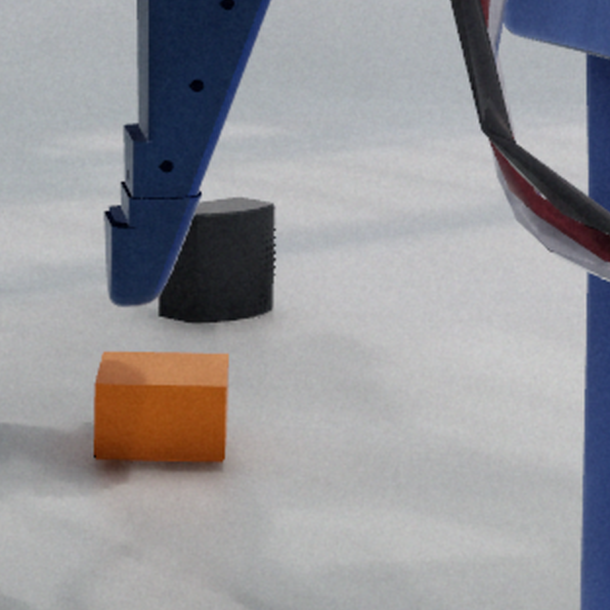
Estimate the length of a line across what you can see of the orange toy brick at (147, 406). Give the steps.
Real size ≈ 1.6 cm
Edge pixels: (93, 406), (228, 406)
Apparent size = 228 − 93 = 135 px
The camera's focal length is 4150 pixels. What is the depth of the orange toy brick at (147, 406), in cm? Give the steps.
Distance from the camera = focal length × real size ÷ apparent size = 4150 × 1.6 ÷ 135 = 49.2 cm
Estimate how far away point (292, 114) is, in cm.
80.6
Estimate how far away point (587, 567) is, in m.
0.281
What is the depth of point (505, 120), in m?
0.240
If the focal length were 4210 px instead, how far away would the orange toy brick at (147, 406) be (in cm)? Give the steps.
Distance from the camera = focal length × real size ÷ apparent size = 4210 × 1.6 ÷ 135 = 49.9 cm
